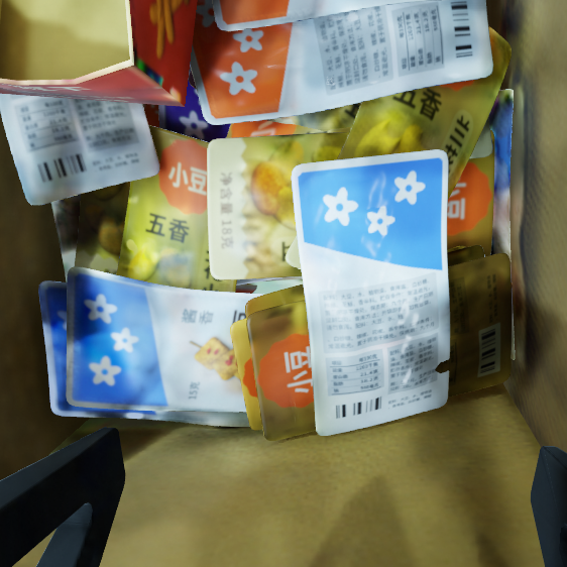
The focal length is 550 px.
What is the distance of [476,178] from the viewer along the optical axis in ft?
0.819

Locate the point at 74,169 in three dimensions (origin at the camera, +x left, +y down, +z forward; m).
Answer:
(0.087, -0.048, 0.238)

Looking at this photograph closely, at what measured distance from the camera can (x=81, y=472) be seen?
0.099 metres

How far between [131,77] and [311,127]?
0.085 meters

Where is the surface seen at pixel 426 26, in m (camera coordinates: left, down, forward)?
(-0.058, -0.103, 0.217)

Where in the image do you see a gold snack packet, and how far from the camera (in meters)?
(483, 353), 0.257 meters

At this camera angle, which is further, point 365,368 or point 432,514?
point 365,368

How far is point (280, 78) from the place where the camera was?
220 millimetres

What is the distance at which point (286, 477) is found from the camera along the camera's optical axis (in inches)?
9.05

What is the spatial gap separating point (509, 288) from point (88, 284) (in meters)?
0.188

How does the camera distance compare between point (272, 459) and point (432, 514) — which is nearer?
point (432, 514)

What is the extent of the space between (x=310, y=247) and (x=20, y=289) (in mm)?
132

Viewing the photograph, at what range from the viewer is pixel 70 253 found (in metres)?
0.275

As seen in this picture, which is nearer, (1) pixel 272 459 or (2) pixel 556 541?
(2) pixel 556 541

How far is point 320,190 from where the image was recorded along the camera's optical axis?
8.65 inches

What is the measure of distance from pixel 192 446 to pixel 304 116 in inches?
6.25

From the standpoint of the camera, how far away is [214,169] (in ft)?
0.759

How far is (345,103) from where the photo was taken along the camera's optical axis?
0.728ft
